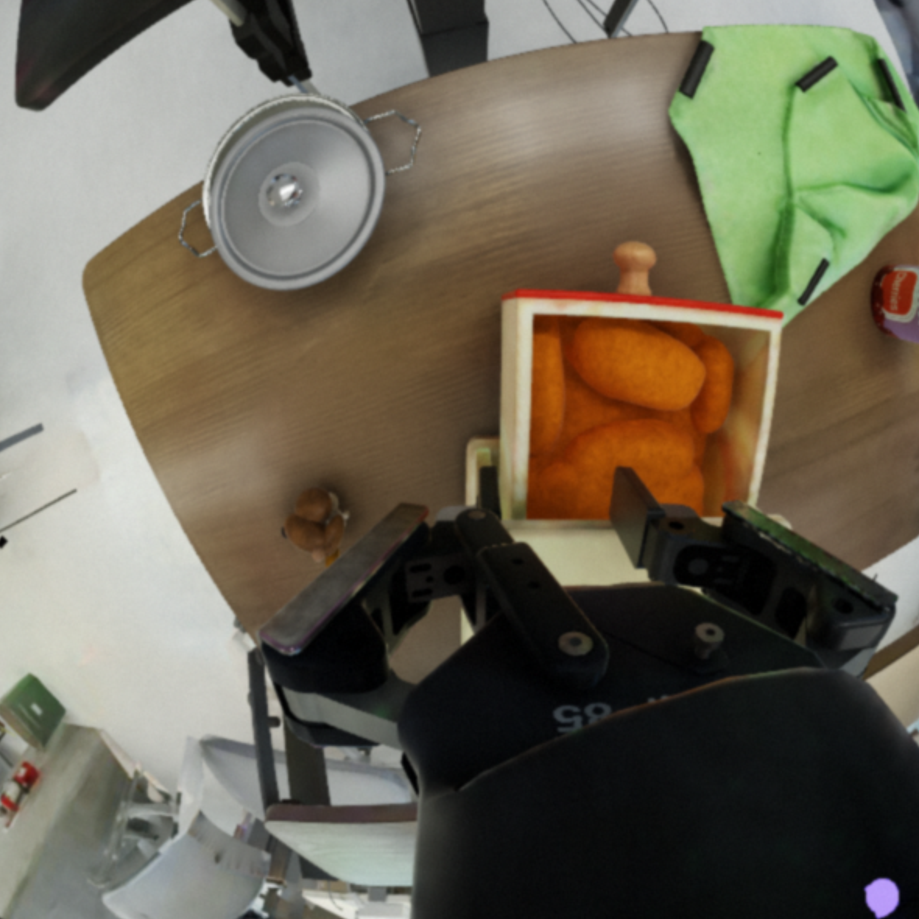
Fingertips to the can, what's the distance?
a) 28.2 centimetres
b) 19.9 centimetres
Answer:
a
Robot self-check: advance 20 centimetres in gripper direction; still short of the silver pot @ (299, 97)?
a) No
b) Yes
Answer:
a
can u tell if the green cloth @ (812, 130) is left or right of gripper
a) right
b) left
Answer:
a
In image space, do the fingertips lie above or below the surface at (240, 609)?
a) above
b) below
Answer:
a
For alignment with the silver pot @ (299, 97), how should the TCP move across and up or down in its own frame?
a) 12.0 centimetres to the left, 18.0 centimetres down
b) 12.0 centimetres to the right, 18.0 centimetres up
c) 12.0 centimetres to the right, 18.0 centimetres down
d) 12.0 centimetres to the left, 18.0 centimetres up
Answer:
d
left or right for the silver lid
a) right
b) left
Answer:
b
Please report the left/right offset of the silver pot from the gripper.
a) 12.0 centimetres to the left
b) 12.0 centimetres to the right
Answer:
a
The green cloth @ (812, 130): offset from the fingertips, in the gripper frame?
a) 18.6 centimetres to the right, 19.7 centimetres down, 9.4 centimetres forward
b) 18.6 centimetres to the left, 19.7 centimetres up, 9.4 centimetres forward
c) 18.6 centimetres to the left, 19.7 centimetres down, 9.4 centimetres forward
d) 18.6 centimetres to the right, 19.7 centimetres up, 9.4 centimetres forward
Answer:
d
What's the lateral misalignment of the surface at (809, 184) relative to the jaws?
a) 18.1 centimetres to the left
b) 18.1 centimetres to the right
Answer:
b
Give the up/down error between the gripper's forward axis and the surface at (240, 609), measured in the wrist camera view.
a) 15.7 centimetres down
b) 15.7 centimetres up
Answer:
a
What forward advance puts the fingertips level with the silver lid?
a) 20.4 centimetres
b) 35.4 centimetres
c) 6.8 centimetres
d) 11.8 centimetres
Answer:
c
